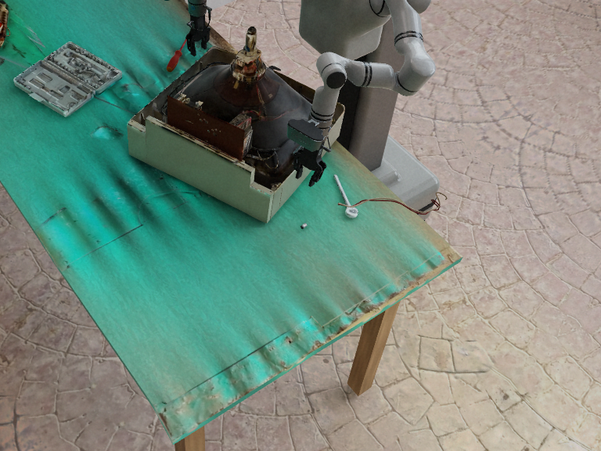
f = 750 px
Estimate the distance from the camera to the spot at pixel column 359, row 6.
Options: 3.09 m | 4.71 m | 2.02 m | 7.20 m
2.02 m

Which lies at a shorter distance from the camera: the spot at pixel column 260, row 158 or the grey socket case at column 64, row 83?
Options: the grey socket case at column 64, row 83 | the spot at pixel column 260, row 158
the spot at pixel column 260, row 158

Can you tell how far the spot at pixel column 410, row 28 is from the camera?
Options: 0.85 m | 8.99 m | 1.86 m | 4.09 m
1.86 m

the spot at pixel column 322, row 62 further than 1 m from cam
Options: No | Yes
Yes

